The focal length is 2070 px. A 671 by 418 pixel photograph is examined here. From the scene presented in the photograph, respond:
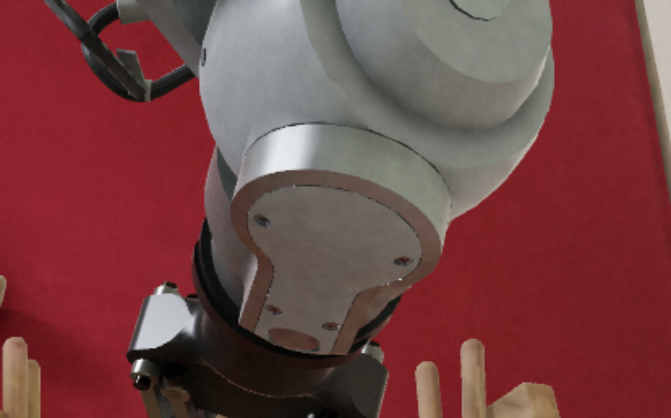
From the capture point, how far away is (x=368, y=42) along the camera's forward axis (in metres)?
0.534

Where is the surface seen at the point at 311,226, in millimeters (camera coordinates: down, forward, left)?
(4, 542, 6)

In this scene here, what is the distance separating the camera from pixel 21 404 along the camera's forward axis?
824 millimetres

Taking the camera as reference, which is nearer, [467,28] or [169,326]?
[467,28]

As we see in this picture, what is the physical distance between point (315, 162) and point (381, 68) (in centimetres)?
3.0

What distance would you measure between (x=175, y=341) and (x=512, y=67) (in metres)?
0.223

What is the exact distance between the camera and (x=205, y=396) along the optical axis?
2.444 feet

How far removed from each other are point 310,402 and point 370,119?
217 millimetres

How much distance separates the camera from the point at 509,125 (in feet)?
1.832

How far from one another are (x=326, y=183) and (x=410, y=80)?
3.4 cm

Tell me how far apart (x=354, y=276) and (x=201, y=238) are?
115 mm

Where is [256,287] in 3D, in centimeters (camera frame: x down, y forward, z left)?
(2.2, 58.2, 2.2)

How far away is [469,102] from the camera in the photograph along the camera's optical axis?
1.767ft

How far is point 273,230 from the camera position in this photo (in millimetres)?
550

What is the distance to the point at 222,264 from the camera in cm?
65.0

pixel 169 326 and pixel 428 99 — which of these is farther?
pixel 169 326

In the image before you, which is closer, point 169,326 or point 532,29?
point 532,29

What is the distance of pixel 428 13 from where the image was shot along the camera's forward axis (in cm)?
53.2

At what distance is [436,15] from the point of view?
1.750ft

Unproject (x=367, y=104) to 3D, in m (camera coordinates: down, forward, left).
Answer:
(-0.027, 0.535, -0.008)
